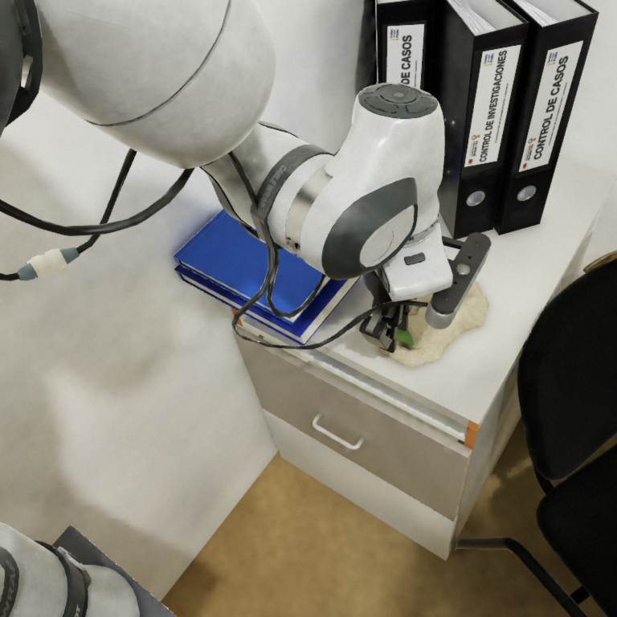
The camera is separated from the spot at pixel column 255, row 504 by 1.45 metres.
Measured from the camera, the spot at pixel column 217, row 262 is 0.85 metres away.
Looking through the camera, the spot at pixel column 111, row 47 is about 0.24 metres away.
The range from the camera to the spot at pixel column 606, row 346 is 0.88 metres.
The spot at pixel column 455, row 613 has a depth from the camera of 1.25 metres.
Measured from the camera, the farther of the spot at pixel column 461, row 283 and the spot at pixel column 212, row 432 is the spot at pixel column 212, row 432.
The distance of the spot at pixel column 606, row 346 from the spot at pixel column 255, row 504 is about 0.93 metres.
From the spot at pixel column 217, row 262 to the spot at pixel column 455, row 613 it is 0.94 metres.
